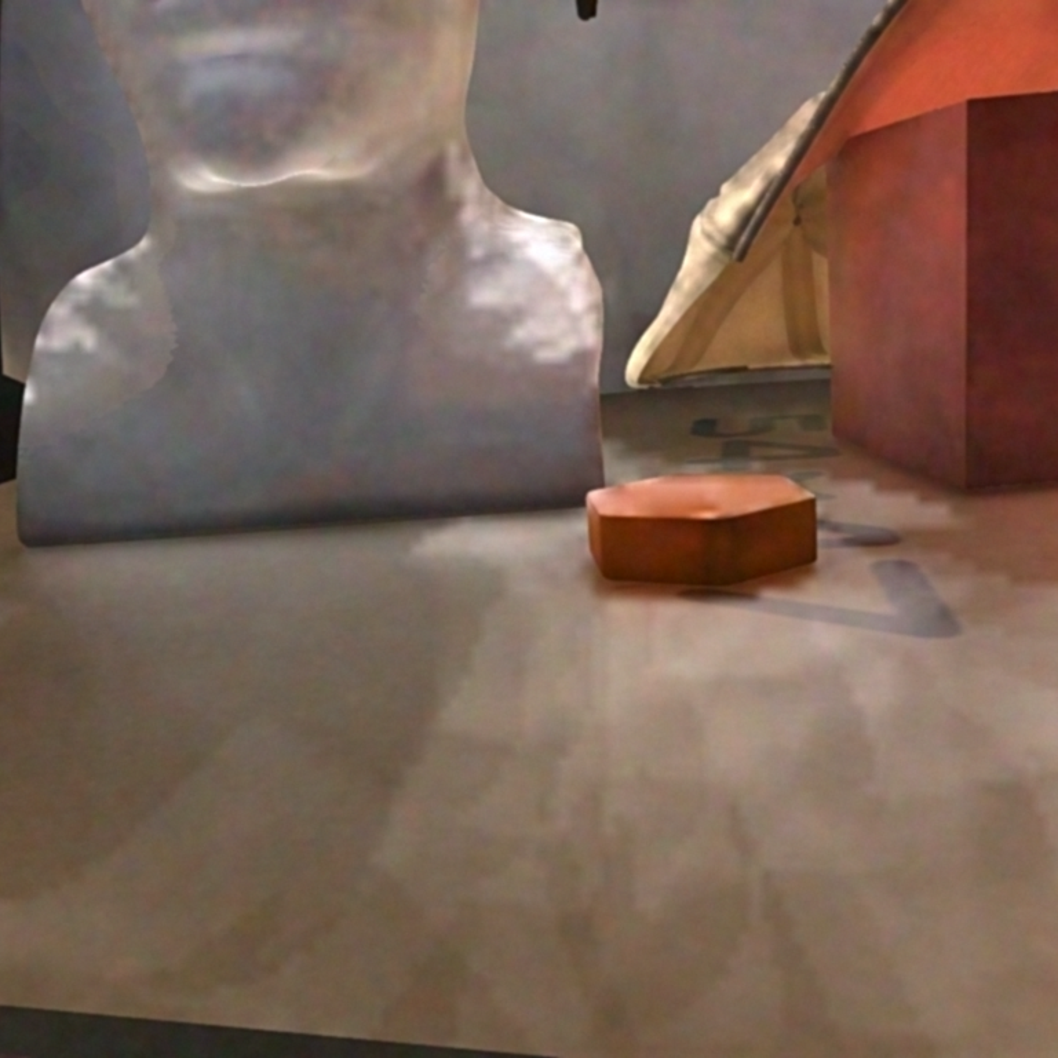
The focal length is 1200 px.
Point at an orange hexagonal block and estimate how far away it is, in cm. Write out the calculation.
Location: (721, 551)
Opposite edges: (588, 530), (816, 530)
Span in pixels = 816 − 588 = 228 px
Real span ≈ 5.0 cm
Depth = focal length × real span ÷ span in pixels = 1200 × 5.0 ÷ 228 = 26.3 cm
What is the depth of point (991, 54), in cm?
36.5
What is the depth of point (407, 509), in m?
0.345
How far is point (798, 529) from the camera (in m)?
0.258
